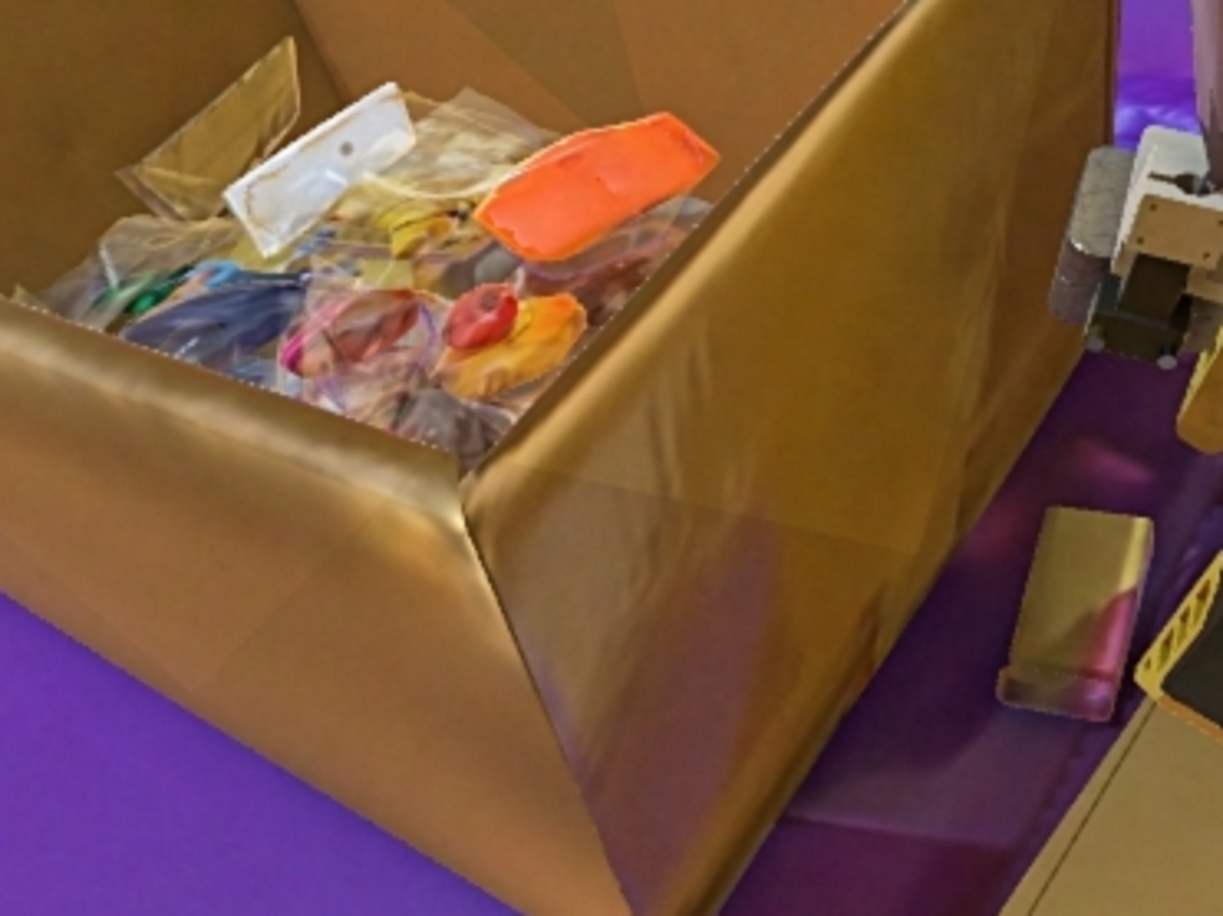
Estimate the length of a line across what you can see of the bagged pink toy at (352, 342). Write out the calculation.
Physical size ≈ 5.0 cm
Opposite edges: (293, 323), (444, 373)
Size in pixels = √((444 - 293)² + (373 - 323)²) = 159 px
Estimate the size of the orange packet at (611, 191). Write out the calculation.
Physical size ≈ 8.6 cm
Opposite edges: (494, 236), (716, 151)
Size in pixels = √((716 - 494)² + (236 - 151)²) = 238 px
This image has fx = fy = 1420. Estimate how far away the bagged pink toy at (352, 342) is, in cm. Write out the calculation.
Depth = focal length × physical size / size in pixels = 1420 × 5.0 / 159 = 44.7 cm
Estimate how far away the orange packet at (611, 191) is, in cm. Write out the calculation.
Depth = focal length × physical size / size in pixels = 1420 × 8.6 / 238 = 51.3 cm
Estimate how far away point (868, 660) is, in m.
0.437
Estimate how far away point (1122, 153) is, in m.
0.350
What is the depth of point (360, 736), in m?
0.382
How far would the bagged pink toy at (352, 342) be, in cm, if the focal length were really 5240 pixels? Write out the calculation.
Depth = focal length × physical size / size in pixels = 5240 × 5.0 / 159 = 164.8 cm
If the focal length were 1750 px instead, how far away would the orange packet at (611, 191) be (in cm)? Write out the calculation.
Depth = focal length × physical size / size in pixels = 1750 × 8.6 / 238 = 63.2 cm
